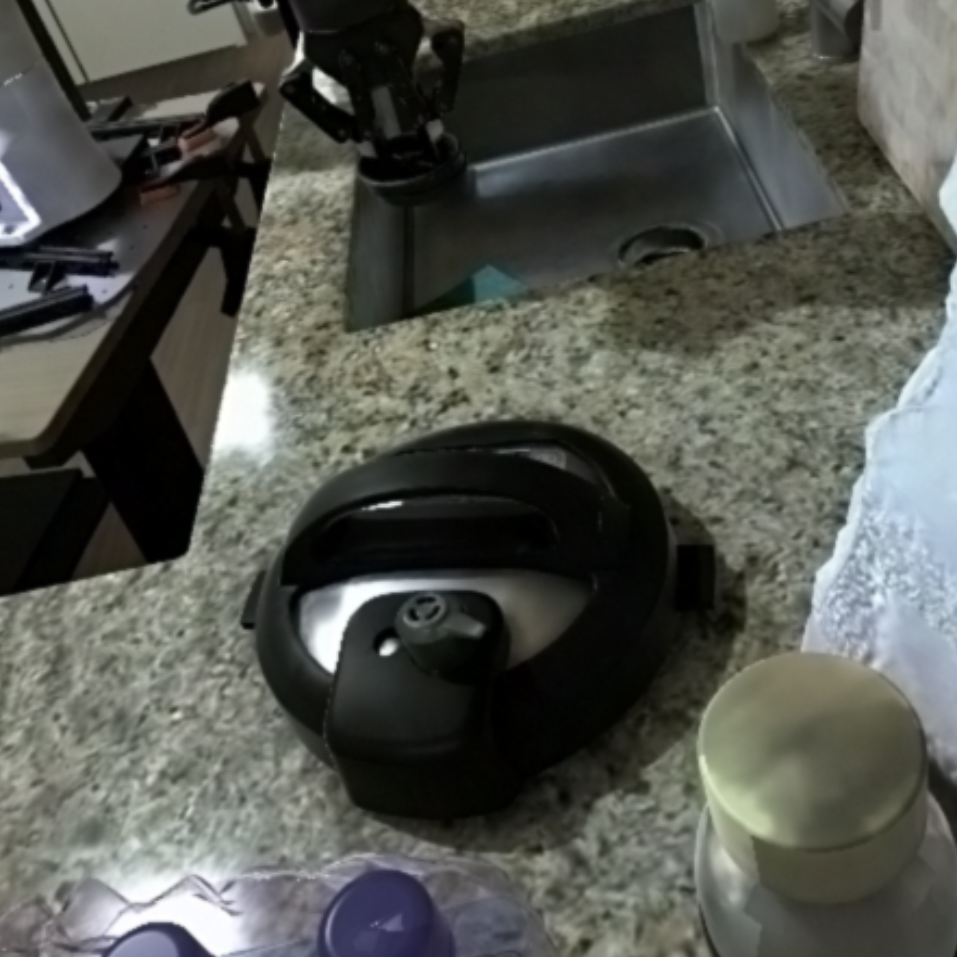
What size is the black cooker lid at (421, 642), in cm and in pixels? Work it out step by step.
True span: about 21.9 cm
Edge pixels: (303, 743), (635, 462)
Span in the image = sqrt((635 - 303)^2 + (743 - 462)^2) = 435 px
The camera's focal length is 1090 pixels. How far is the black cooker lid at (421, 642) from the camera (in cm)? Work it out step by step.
Distance from the camera = focal length * true span / span in the image = 1090 * 21.9 / 435 = 54.9 cm
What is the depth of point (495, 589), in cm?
53.4
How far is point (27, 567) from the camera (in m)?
1.588
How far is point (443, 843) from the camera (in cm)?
49.5
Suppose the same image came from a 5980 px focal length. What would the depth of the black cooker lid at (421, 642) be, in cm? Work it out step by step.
Distance from the camera = focal length * true span / span in the image = 5980 * 21.9 / 435 = 301.1 cm
